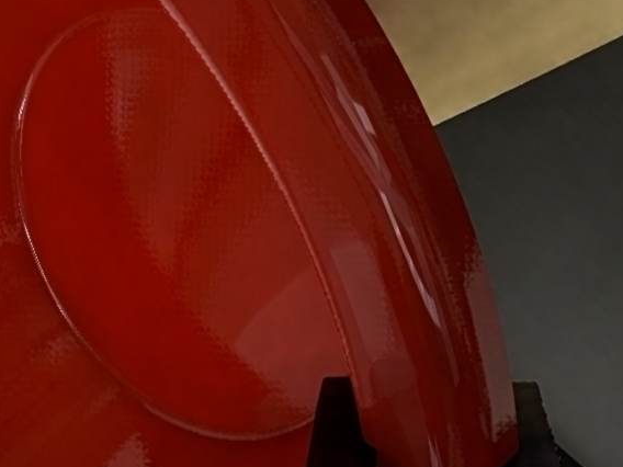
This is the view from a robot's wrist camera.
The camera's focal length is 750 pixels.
Where along the depth axis is the spot at pixel (56, 186), counting from the camera? Roughly is fine. Answer: ~17cm
the camera and the spot at pixel (229, 419) more than 7cm apart? Answer: Yes
Give me the depth of the spot at pixel (35, 27). Roughly is fine. Answer: ~15cm
